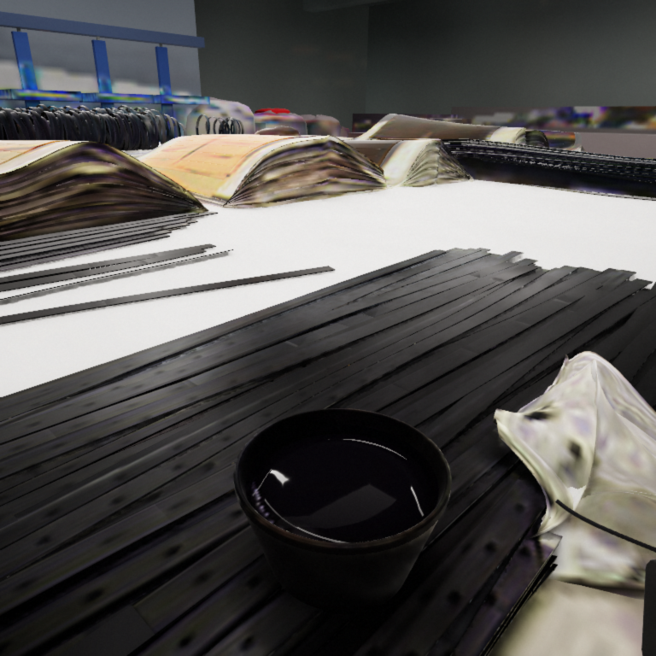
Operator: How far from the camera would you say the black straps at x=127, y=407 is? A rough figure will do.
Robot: It's roughly 10 inches from the lens.
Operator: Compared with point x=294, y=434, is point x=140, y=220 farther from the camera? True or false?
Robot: True.
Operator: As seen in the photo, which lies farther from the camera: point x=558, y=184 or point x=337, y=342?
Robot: Looks like point x=558, y=184.
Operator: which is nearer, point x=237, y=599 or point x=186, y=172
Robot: It's point x=237, y=599.
